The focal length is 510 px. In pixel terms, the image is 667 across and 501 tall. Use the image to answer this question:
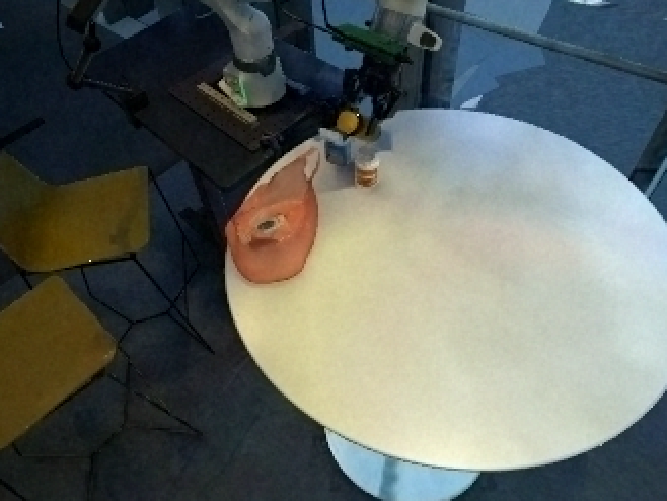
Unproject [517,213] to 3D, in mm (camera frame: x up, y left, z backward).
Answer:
(78, -382, -1162)

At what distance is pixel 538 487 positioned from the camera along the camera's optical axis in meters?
1.808

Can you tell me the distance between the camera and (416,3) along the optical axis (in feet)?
2.937

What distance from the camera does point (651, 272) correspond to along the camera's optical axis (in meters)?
1.062

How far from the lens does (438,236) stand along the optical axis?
3.711 ft

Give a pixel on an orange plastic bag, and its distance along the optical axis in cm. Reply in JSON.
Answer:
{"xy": [282, 199], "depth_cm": 120.1}

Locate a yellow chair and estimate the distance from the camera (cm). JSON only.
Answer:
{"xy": [47, 335], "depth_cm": 139.4}

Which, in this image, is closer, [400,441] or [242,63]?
[400,441]

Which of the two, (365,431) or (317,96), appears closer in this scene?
(365,431)

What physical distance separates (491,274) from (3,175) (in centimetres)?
152.2

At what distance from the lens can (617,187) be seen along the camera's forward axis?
1.198 metres

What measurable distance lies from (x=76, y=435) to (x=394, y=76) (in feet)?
6.080

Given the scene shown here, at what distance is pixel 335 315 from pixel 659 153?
130.7 centimetres

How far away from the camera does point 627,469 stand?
184.3 centimetres

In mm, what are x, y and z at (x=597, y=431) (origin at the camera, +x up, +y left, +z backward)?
(-289, -409, -881)

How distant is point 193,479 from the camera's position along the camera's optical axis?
182.5cm

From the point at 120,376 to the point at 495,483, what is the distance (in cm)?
150.8

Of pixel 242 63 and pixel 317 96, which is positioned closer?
pixel 242 63

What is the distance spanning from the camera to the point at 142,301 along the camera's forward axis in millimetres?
2325
